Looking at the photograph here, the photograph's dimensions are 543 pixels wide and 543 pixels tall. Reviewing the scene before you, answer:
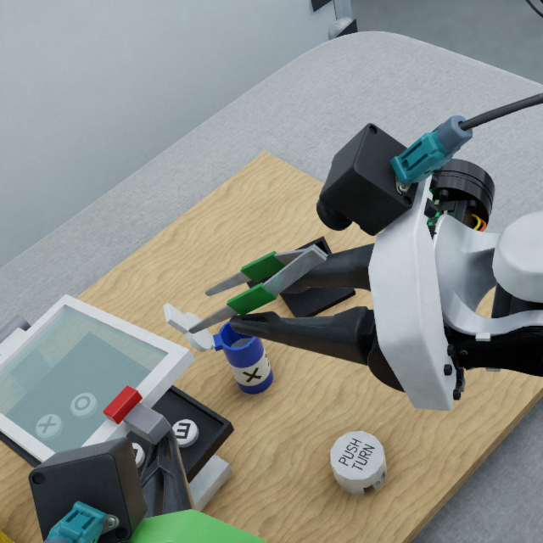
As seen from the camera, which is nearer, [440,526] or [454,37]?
[440,526]

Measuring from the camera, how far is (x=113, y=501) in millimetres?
256

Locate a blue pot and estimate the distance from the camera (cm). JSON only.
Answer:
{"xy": [242, 360], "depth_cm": 51.2}

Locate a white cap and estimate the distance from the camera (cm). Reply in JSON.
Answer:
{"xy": [360, 448], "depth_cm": 47.8}

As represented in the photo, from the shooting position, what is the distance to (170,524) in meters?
0.267

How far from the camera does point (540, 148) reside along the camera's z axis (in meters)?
0.688

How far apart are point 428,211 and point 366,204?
25 mm

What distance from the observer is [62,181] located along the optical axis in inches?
37.56

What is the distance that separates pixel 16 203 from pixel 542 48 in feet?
3.065

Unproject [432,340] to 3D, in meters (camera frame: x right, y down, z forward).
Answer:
(0.064, 0.028, 0.315)

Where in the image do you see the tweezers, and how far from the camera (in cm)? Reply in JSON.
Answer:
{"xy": [306, 259], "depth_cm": 37.2}

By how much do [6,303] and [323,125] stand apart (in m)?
0.335

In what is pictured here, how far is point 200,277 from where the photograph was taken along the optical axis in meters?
0.625

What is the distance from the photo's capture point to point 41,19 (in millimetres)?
830

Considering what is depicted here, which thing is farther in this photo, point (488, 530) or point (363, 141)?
point (488, 530)

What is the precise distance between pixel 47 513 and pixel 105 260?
0.451 meters

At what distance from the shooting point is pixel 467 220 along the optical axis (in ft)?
1.280

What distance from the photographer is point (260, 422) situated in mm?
528

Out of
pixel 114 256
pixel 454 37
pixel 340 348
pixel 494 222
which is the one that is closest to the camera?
pixel 340 348

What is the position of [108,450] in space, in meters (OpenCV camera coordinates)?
(-0.054, 0.059, 0.261)
